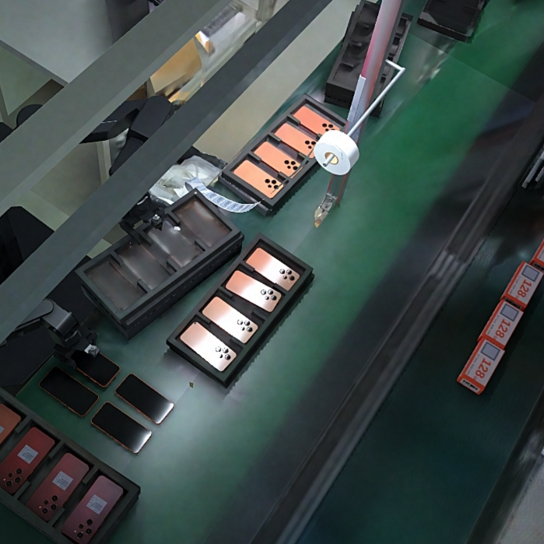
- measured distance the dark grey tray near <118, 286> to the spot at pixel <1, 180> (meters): 1.19
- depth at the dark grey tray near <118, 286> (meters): 2.38
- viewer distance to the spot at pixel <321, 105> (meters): 2.89
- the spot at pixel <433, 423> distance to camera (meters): 2.41
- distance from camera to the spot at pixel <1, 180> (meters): 1.20
